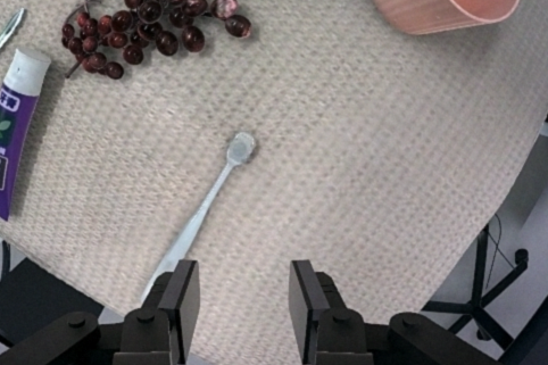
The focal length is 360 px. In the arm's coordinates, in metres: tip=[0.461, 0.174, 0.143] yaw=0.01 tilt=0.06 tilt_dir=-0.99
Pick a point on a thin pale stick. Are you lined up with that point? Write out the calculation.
Thin pale stick: at (240, 142)
Going straight down, the gripper lands at: (238, 177)
Gap right in the picture ~ 0.002 m
Gap up in the picture ~ 0.031 m
Picture right, in the arm's axes = (cos(yaw), sin(yaw)) = (cos(0.01), sin(0.01)) = (1.000, 0.010)
Picture up, in the arm's axes = (-sin(yaw), cos(yaw)) = (-0.010, 1.000)
Move = gap right * picture right + gap up * picture up = 0.002 * (1.000, 0.010) + 0.031 * (-0.010, 1.000) = (0.002, 0.031) m
New position = tip + move = (0.461, 0.174) + (0.002, 0.031) = (0.463, 0.205) m
Distance to move = sqrt(0.002**2 + 0.031**2) = 0.031 m
Lined up (within 0.02 m)? 0.031 >= 0.02, so no
